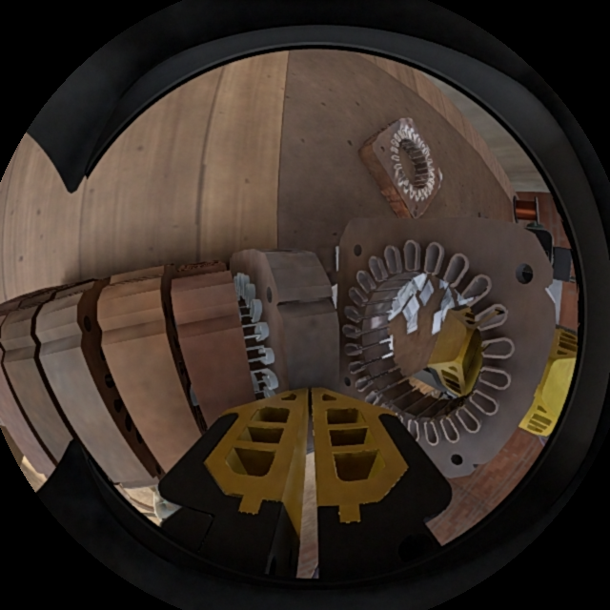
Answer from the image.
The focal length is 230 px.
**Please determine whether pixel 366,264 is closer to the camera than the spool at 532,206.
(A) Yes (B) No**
(A) Yes

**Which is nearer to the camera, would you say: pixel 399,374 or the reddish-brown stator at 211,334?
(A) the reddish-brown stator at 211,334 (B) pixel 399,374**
(A) the reddish-brown stator at 211,334

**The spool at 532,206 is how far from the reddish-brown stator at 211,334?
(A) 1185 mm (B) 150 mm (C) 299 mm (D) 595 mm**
(A) 1185 mm

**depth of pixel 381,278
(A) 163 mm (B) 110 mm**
(B) 110 mm

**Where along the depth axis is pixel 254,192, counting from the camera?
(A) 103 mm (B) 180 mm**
(B) 180 mm

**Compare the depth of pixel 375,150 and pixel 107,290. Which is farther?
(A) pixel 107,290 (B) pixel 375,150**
(B) pixel 375,150

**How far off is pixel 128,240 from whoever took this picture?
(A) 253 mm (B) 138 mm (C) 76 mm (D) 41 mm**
(B) 138 mm

